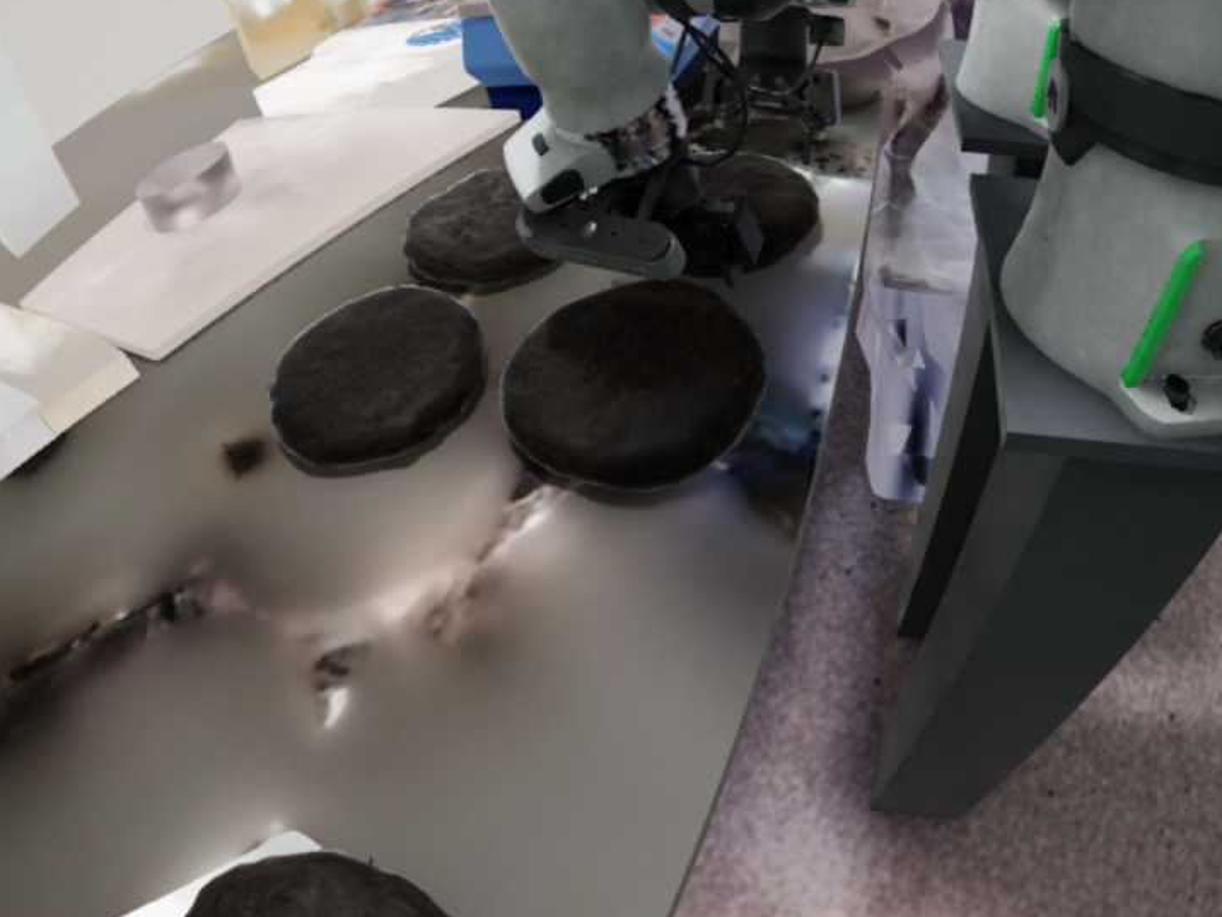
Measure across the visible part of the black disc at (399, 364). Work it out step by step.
True size ≈ 19.8 cm
Endpoints: (276, 436), (475, 320)
Size in pixels = √((475 − 276)² + (436 − 320)²) = 230 px
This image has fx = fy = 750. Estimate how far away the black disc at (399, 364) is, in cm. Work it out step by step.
Depth = focal length × true size ÷ size in pixels = 750 × 19.8 ÷ 230 = 64.6 cm
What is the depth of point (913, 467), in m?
1.106
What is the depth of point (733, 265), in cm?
59.8
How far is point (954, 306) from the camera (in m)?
0.830
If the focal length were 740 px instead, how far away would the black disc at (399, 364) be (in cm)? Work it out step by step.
Depth = focal length × true size ÷ size in pixels = 740 × 19.8 ÷ 230 = 63.7 cm
